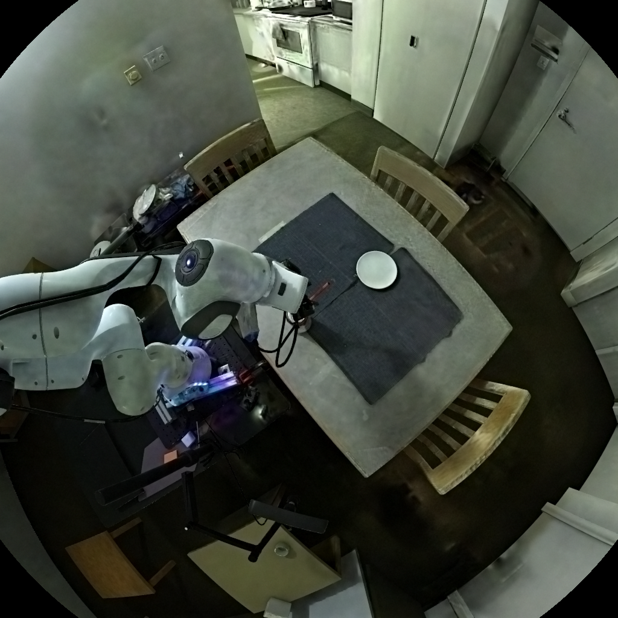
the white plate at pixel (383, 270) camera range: 86.5 cm
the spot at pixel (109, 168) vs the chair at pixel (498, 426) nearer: the chair at pixel (498, 426)
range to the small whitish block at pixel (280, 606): 73.0 cm
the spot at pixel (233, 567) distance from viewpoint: 86.1 cm
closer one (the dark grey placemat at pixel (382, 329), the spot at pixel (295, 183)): the dark grey placemat at pixel (382, 329)
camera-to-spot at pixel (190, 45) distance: 83.4 cm
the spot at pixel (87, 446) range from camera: 78.2 cm
